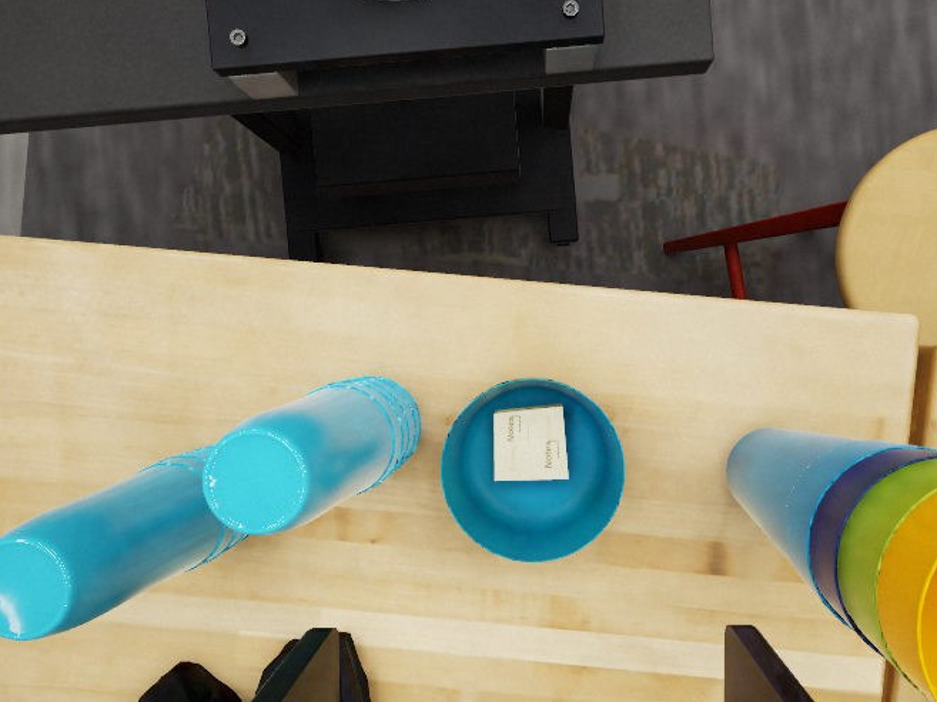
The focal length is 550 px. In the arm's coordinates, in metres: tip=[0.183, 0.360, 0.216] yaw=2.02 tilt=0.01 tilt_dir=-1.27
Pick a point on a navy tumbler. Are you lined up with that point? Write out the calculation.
Navy tumbler: pixel (825, 545)
Spot straight below the gripper: (536, 447)
Error right in the image ≈ 0.129 m
Error up in the image ≈ -0.016 m
Image right, in the arm's axes = (cos(yaw), sin(yaw)) = (cos(2.02), sin(2.02)) = (-0.434, 0.901)
Image up, in the arm's axes = (-sin(yaw), cos(yaw)) = (-0.901, -0.434)
Move = error right × image right + error up × image up = 0.129 × (-0.434, 0.901) + (-0.016) × (-0.901, -0.434) = (-0.042, 0.123) m
New position = tip + move = (0.183, 0.360) + (-0.042, 0.123) = (0.141, 0.483) m
Distance to move = √((-0.042)² + 0.123²) = 0.130 m
Lined up (within 0.02 m)? 0.130 ≥ 0.02, so no
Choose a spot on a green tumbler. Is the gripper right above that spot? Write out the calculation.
Green tumbler: pixel (867, 535)
Spot straight below the gripper: (536, 447)
Error right in the image ≈ 0.132 m
Error up in the image ≈ -0.003 m
Image right, in the arm's axes = (cos(yaw), sin(yaw)) = (cos(2.02), sin(2.02)) = (-0.434, 0.901)
Image up, in the arm's axes = (-sin(yaw), cos(yaw)) = (-0.901, -0.434)
Move = error right × image right + error up × image up = 0.132 × (-0.434, 0.901) + (-0.003) × (-0.901, -0.434) = (-0.055, 0.120) m
New position = tip + move = (0.183, 0.360) + (-0.055, 0.120) = (0.128, 0.480) m
Distance to move = √((-0.055)² + 0.120²) = 0.132 m
Lined up (within 0.02 m)? 0.132 ≥ 0.02, so no
